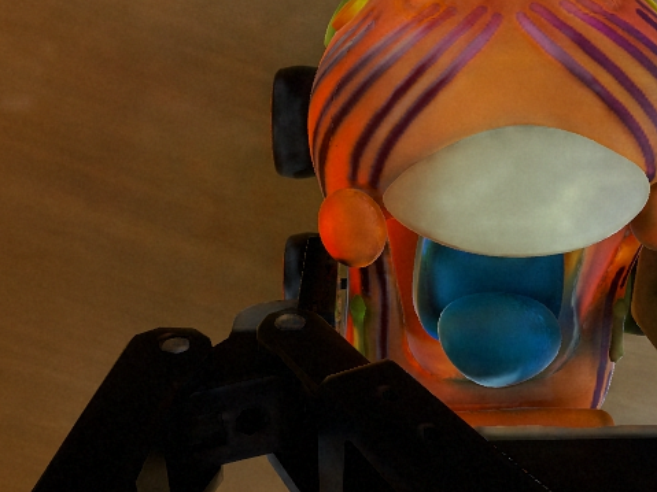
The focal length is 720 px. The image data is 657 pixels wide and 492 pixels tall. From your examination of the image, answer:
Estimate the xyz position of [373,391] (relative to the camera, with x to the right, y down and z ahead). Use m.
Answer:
(0.006, 0.019, 0.095)

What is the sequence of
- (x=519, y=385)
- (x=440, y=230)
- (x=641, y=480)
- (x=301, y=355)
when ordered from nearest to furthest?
(x=641, y=480) < (x=301, y=355) < (x=440, y=230) < (x=519, y=385)

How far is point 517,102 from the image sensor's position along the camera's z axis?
0.135 m

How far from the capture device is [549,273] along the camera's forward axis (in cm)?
15.7

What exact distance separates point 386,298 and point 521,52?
5.7 centimetres

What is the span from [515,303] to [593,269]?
0.062 feet

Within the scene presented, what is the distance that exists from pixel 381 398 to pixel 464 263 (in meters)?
0.070

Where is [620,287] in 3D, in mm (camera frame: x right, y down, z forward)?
(64, 9, 155)

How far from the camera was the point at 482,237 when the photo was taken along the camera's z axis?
0.427 ft

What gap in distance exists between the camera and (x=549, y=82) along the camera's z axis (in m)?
0.134

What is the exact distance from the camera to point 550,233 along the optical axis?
0.426 feet

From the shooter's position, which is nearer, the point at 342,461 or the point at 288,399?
the point at 342,461

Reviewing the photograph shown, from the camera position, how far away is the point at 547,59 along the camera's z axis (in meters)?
0.134

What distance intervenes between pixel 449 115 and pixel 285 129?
0.044 metres

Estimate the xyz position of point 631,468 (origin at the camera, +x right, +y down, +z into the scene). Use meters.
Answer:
(0.038, 0.028, 0.091)

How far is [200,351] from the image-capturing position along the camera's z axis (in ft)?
0.369

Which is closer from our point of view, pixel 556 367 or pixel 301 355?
pixel 301 355

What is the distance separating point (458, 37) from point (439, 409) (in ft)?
0.249

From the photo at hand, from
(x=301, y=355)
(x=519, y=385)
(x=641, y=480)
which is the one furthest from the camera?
(x=519, y=385)

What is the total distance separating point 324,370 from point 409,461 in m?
0.026

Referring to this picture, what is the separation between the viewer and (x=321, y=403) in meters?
0.100

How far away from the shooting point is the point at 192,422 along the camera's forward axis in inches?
4.57

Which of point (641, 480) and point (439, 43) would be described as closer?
point (641, 480)
